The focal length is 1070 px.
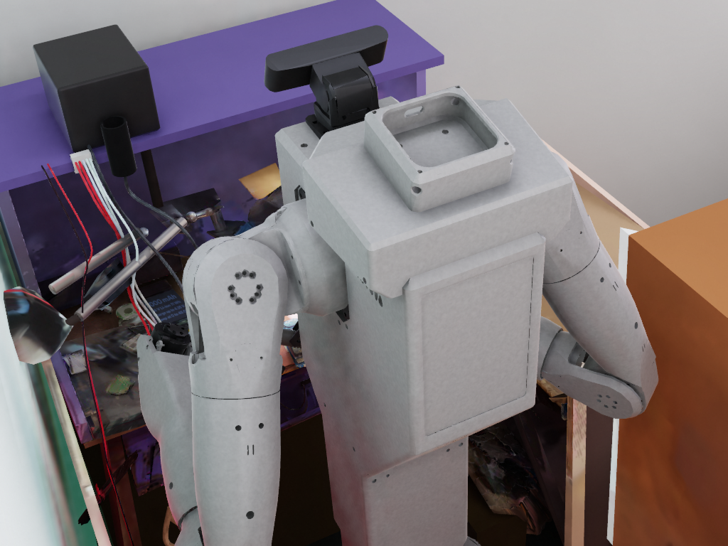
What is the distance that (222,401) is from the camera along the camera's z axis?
52.39 inches

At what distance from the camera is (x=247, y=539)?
1.358 m

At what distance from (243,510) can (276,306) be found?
0.854 feet

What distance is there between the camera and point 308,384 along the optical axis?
2.101 meters

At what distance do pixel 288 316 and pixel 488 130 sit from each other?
1027 millimetres

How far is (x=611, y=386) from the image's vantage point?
168.8cm

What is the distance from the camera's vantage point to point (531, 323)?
4.253ft

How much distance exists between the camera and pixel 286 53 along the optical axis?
1.396 meters

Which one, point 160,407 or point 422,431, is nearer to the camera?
point 422,431

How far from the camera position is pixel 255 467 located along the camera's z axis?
52.96 inches

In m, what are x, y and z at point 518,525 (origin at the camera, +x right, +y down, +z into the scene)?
(0.342, 0.559, 2.361)

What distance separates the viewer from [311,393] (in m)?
2.119

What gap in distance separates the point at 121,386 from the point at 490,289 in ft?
3.167

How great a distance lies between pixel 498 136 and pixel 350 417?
54.5 centimetres

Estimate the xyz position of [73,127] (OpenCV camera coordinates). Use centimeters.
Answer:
(-46.9, -23.5, 172.4)

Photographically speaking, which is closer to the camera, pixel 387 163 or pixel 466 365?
pixel 387 163

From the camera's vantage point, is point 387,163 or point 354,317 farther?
point 354,317
